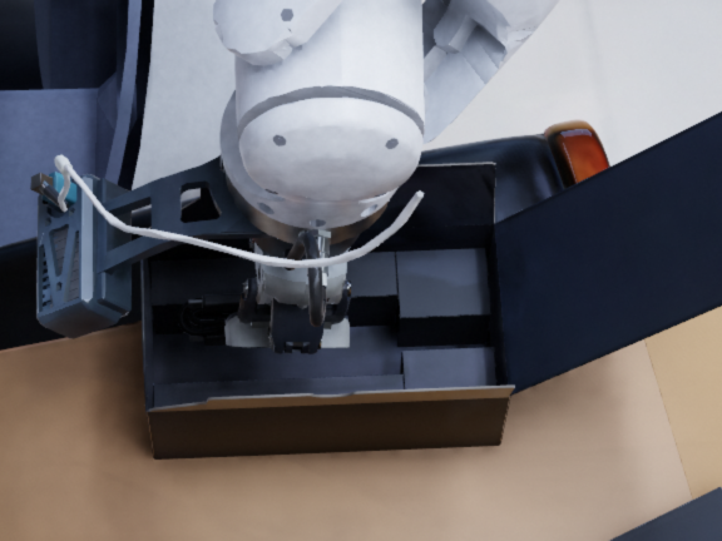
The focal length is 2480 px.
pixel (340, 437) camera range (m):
1.26
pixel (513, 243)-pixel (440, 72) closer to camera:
pixel (440, 72)
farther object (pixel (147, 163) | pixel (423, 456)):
pixel (147, 163)
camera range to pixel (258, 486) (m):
1.27
